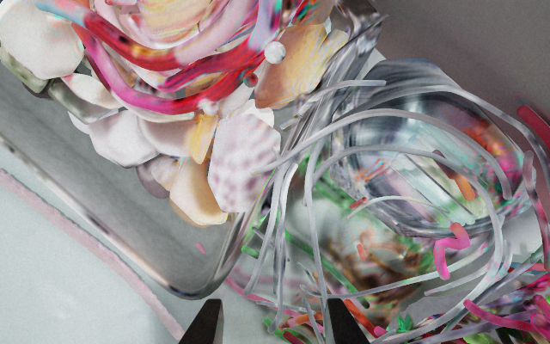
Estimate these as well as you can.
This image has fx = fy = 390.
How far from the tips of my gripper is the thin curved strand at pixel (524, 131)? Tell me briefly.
About 5.6 inches from the thin curved strand at pixel (524, 131).

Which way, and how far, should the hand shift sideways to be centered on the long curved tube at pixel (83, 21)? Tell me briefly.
It comes to 3.8 inches left.

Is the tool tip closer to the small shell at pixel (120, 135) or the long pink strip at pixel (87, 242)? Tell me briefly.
Closest is the small shell.

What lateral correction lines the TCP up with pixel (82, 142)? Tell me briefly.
It comes to 4.8 inches left.

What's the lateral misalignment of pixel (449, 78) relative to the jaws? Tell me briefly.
It's 3.5 inches right.

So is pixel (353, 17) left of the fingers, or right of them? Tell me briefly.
Right, judging by the image.

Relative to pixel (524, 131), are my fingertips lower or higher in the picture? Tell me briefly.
The fingertips are lower in the picture.

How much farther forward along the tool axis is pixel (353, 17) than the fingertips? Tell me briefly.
About 6.4 inches.

